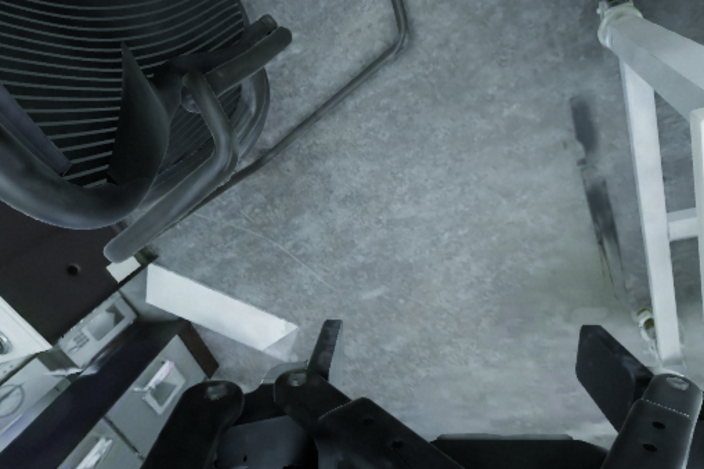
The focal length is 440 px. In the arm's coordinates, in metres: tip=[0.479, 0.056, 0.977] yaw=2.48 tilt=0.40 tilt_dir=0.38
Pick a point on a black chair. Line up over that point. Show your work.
Black chair: at (125, 74)
Spot straight below the gripper: (499, 24)
Gap right in the image: about -0.303 m
Gap up in the image: about 0.031 m (measured in the arm's xy plane; from this camera angle, the point appears below the landing spot)
Image right, in the arm's axes = (cos(yaw), sin(yaw)) = (cos(2.48), sin(2.48)) = (-0.789, 0.614)
Image up, in the arm's axes = (-sin(yaw), cos(yaw)) = (-0.614, -0.789)
Move = gap right * image right + gap up * image up = -0.303 * (-0.789, 0.614) + 0.031 * (-0.614, -0.789) = (0.220, -0.211) m
New position = tip + move = (0.479, 0.056) + (0.220, -0.211) = (0.699, -0.155) m
Length of the move = sqrt(0.220^2 + (-0.211)^2) = 0.305 m
Lined up before moving (within 0.02 m)? 0.305 >= 0.02, so no
